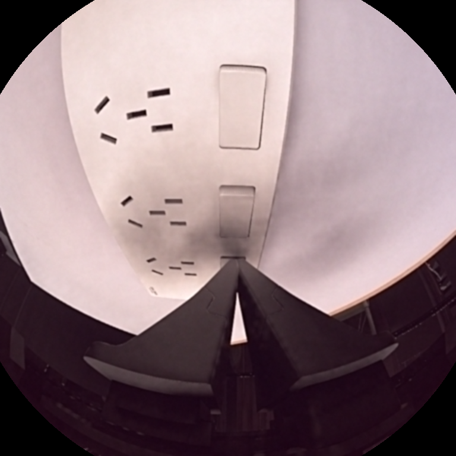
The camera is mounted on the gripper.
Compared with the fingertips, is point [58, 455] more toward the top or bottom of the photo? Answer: bottom
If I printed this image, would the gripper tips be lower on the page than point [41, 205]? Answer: yes
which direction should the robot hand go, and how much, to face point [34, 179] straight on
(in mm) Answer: left 167, up 59
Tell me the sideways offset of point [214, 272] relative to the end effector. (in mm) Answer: left 13
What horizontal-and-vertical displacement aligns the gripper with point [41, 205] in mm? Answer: left 178, up 33
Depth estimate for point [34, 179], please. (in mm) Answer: 86
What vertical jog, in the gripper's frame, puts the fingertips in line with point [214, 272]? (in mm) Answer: down 14
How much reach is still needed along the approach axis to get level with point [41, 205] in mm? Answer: 26
